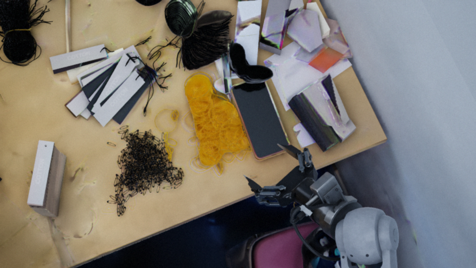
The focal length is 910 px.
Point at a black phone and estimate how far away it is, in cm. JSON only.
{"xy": [268, 131], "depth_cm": 188.2}
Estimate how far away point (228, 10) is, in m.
1.97
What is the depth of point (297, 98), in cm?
189.8
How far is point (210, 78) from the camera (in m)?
1.93
